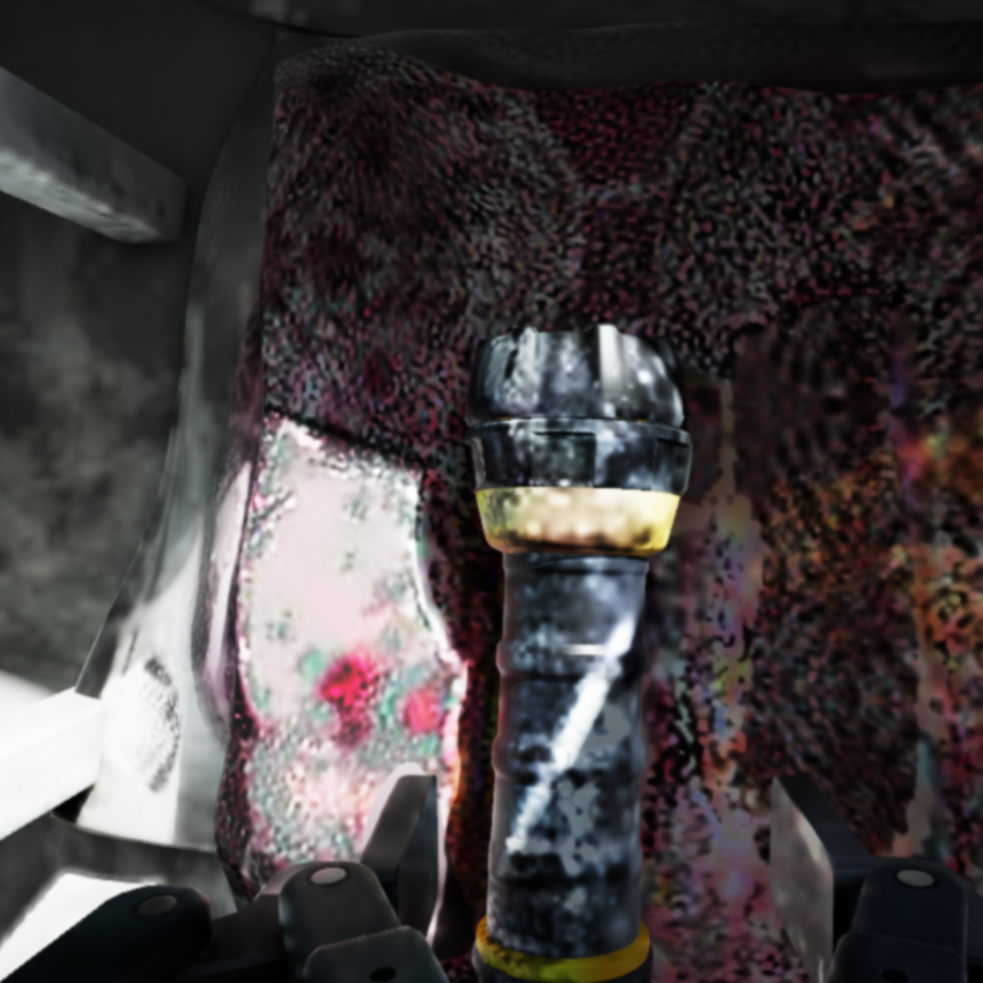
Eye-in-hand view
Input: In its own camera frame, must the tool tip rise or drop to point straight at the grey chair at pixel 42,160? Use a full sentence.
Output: Seen from the hand camera, aiming at the grey chair at pixel 42,160 calls for a shift up.
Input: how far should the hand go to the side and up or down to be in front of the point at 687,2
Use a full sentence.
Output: To line the gripper up with the point at 687,2, it should move 4.1 cm to the right and 24.3 cm up.
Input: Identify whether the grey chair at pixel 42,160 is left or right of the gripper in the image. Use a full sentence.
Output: Compared with the jaws, the grey chair at pixel 42,160 is off to the left.
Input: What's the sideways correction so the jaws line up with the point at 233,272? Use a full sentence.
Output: The lateral shift required before the jaws line up with the point at 233,272 is 13.9 cm to the left.
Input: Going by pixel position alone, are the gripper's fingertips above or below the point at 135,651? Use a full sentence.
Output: The gripper's fingertips appear below the point at 135,651 in the photo.
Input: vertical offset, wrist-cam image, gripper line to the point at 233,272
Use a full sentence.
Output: Viewed through the wrist-mounted camera, the point at 233,272 is displaced vertically from the gripper's boresight by 13.6 cm up.
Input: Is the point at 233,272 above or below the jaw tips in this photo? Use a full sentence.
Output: In the photo, the point at 233,272 is above the jaw tips.
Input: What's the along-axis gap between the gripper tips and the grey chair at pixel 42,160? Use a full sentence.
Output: The approach depth from the fingertips to the grey chair at pixel 42,160 is about 16.7 cm.
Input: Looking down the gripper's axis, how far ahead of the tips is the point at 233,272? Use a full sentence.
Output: Along where the gripper points, the separation between its tips and the point at 233,272 is 20.5 cm.
